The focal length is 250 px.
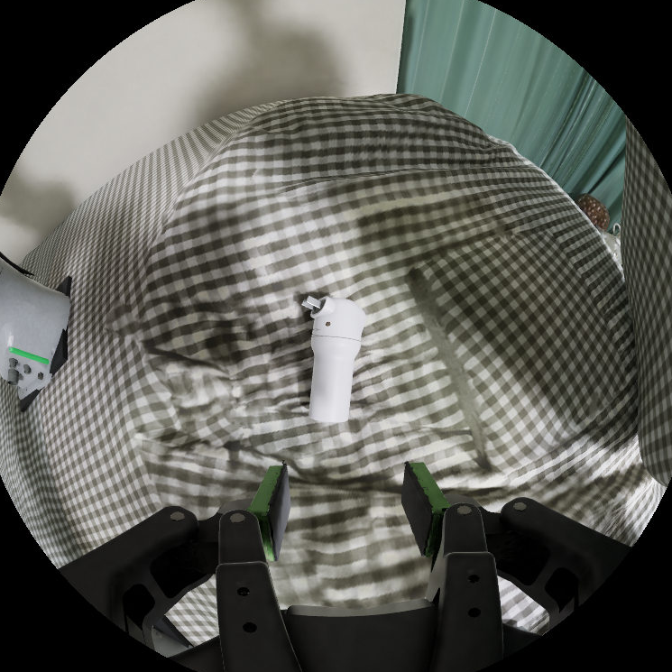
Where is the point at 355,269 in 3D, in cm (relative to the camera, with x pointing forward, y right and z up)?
(26.1, 2.1, 7.1)

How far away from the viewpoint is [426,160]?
0.268 m

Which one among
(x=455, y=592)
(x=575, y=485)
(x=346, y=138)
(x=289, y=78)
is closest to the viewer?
(x=455, y=592)

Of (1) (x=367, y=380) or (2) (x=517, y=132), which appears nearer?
(1) (x=367, y=380)

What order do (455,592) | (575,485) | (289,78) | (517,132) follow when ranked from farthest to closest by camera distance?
(517,132) > (289,78) > (575,485) > (455,592)

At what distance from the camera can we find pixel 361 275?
0.261m

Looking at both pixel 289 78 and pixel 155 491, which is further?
pixel 289 78

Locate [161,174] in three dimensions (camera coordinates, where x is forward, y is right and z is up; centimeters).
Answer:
(32.0, -32.5, 30.1)

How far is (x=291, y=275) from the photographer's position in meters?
0.238

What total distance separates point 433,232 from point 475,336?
5.12 inches

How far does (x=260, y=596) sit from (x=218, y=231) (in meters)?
0.260

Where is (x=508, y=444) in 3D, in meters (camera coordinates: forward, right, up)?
(0.187, 0.167, -0.105)

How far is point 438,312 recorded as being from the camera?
24.6 centimetres

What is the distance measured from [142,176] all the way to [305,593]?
686 mm

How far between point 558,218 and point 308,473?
49.3 cm

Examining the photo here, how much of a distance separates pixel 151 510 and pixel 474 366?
33.1 cm

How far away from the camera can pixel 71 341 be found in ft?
0.711

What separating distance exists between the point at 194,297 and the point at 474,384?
0.285 metres

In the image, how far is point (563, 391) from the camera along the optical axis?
18.9cm

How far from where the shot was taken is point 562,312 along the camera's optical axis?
0.215 metres

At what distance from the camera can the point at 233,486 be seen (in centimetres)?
16.7

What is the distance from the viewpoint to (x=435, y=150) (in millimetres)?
260
